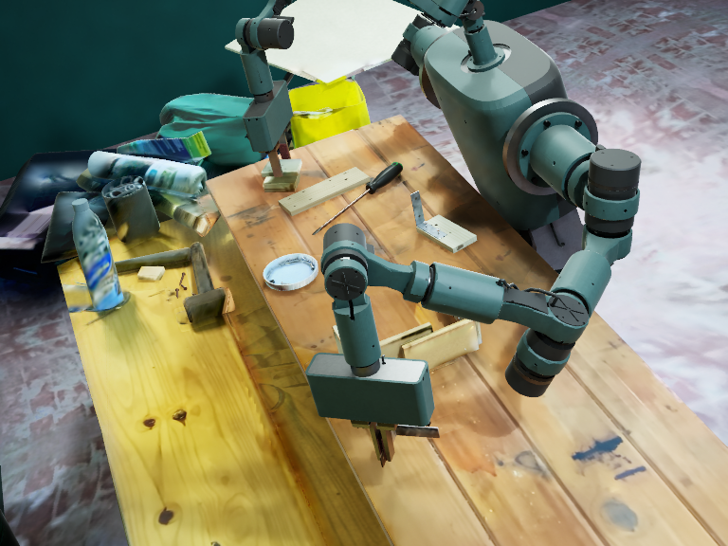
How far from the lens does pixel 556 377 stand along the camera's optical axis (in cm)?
157.0

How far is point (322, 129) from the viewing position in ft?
8.12

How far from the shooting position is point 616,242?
1615mm

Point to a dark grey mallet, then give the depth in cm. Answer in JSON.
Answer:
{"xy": [201, 308], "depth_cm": 208.5}

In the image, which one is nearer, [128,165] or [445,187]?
[445,187]

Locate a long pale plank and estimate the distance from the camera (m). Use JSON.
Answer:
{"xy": [334, 186], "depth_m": 2.131}

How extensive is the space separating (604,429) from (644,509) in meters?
0.15

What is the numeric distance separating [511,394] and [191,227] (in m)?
1.03

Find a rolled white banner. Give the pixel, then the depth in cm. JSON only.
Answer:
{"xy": [104, 167], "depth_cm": 247.3}

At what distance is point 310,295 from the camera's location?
1.86 m

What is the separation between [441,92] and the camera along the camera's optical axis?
1.92 meters

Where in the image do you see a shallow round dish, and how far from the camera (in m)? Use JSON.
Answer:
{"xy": [289, 271], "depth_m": 1.926}

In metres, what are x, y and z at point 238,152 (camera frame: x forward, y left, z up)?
(2.416, 0.280, 0.270)

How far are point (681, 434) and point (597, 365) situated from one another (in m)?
0.18

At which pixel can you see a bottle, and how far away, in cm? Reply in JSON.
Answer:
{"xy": [100, 272], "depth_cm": 214.4}

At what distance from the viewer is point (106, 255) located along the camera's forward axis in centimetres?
214.1

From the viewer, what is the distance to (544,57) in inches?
71.23

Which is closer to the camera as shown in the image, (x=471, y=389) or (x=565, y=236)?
(x=471, y=389)

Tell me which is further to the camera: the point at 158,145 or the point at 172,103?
the point at 172,103

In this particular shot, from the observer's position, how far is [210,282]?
2.16 m

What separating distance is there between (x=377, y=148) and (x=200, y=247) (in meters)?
0.43

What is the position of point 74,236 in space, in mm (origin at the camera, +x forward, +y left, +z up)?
(2118, 566, 71)
